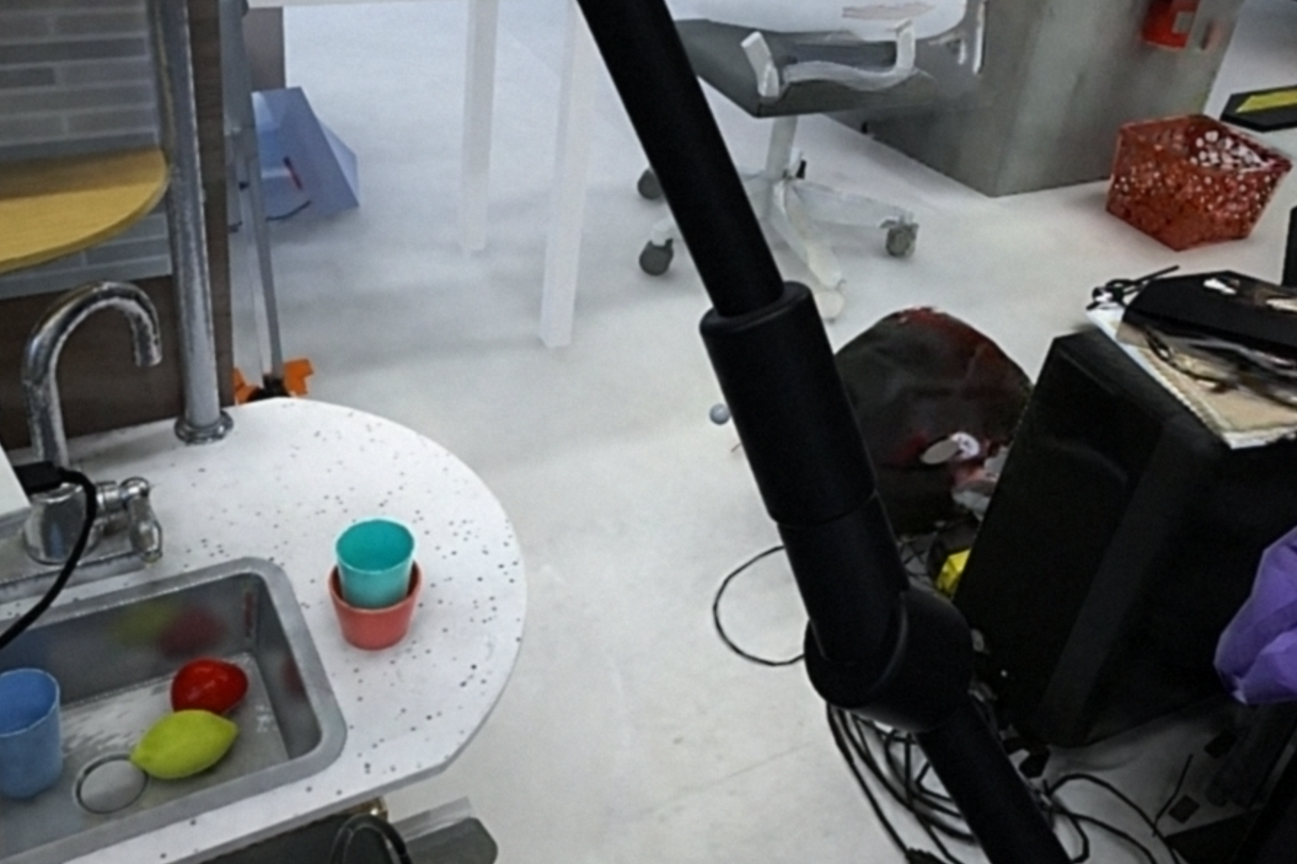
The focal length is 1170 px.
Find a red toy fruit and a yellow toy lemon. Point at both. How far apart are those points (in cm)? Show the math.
Red toy fruit: pixel (227, 687), depth ≈ 76.2 cm
Yellow toy lemon: pixel (195, 747), depth ≈ 71.8 cm
Offset in the image plane ≈ 2.1 cm
Depth offset = 76.2 − 71.8 = 4.4 cm
Distance = √(offset in the image plane² + depth offset²) = √(2.1² + 4.4²) = 4.9 cm
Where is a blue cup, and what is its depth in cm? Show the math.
Pixel: (23, 763)
Edges: (11, 671), (17, 799)
Apparent size = √((17 − 11)² + (799 − 671)²) = 128 px
True size ≈ 7.6 cm
Depth = focal length × true size / apparent size = 1170 × 7.6 / 128 = 69.5 cm
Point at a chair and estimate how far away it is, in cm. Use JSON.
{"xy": [802, 57], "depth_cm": 222.0}
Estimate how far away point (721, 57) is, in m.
2.24
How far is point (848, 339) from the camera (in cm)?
223.7
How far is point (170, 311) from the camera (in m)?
0.89
